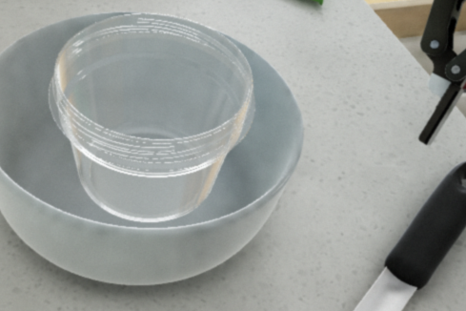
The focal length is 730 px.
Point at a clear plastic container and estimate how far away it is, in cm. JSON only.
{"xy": [159, 116], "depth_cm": 46.2}
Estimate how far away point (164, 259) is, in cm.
35.2
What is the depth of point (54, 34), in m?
0.437
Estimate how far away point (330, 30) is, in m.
0.585
